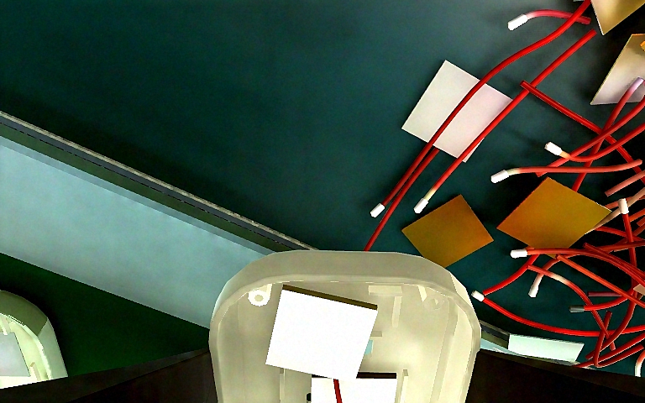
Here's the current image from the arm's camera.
Input: distance between the white square block @ x=296, y=345 and point x=316, y=97? (Unit: m) Just the number.
Output: 0.065
Input: If I drew a straight line from point x=10, y=163 to point x=438, y=347, how long would it be? (Unit: m) Just the number.
Output: 0.120
Input: Camera-to-white square block @ x=296, y=345 range? (Unit: m) Just the number.
Output: 0.105
Input: How far away does point x=10, y=163 sit from the point where this was shot? (Unit: m) Just the number.
Output: 0.128
